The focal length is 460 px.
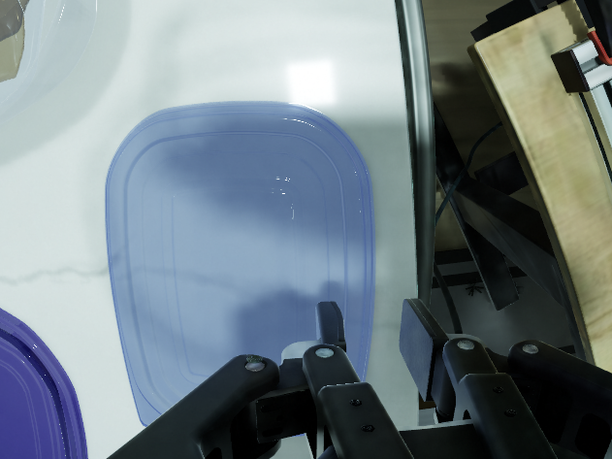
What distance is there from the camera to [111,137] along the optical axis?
7.38 inches

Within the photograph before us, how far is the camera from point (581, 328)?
0.424 m

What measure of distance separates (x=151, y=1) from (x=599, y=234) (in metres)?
0.424

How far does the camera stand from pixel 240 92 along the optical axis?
18.1 centimetres

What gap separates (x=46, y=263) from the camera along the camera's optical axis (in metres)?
0.203

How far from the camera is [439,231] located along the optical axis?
1120 mm

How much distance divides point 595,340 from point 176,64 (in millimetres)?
470

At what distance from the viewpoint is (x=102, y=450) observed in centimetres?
22.9

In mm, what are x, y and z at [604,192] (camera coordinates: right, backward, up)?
(287, -374, 37)

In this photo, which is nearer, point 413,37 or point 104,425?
point 104,425

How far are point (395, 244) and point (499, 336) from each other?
1139 millimetres

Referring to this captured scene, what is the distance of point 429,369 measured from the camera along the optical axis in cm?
12.9

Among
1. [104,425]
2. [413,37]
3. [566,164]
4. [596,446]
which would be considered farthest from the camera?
[566,164]

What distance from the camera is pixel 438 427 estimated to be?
0.089 meters

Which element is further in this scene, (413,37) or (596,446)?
(413,37)

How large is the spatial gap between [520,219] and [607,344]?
0.236m

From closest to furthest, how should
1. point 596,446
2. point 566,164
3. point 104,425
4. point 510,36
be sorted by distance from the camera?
point 596,446 → point 104,425 → point 510,36 → point 566,164

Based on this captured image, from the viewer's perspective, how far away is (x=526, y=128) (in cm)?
36.7

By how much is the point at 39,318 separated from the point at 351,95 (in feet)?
0.626

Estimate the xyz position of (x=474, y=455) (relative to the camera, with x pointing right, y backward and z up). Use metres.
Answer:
(0.033, -0.078, -0.044)

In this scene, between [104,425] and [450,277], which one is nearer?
[104,425]

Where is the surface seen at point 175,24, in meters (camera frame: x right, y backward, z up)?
(-0.055, -0.175, 0.087)

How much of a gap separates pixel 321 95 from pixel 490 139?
3.296 feet
